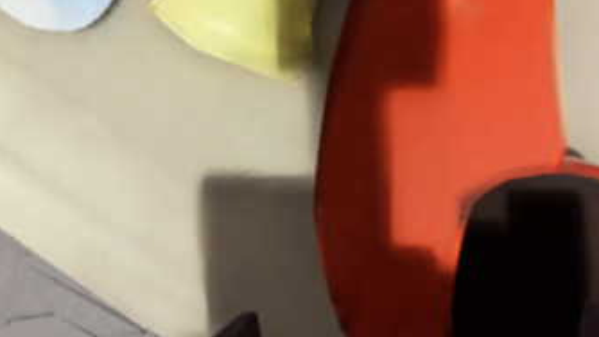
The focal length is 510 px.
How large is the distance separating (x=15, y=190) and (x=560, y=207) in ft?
0.646

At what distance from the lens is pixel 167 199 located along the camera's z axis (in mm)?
200

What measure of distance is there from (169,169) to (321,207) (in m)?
0.095

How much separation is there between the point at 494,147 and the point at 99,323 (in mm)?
419

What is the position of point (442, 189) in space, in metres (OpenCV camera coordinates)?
(0.033, 0.004, 0.112)

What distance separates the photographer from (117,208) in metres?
0.207

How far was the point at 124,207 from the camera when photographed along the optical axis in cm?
20.6

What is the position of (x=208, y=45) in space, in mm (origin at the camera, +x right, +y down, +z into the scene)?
(-29, -42, 177)

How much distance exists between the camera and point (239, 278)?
0.640 feet

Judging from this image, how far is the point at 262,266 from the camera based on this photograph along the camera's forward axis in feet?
0.628

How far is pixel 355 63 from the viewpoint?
0.113 metres

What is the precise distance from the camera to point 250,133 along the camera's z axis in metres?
0.186

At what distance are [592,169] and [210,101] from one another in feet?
0.424

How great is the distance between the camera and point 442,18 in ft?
0.353

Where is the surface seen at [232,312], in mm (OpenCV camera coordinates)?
(-22, 51, 198)

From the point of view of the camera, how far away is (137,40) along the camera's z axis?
0.639ft
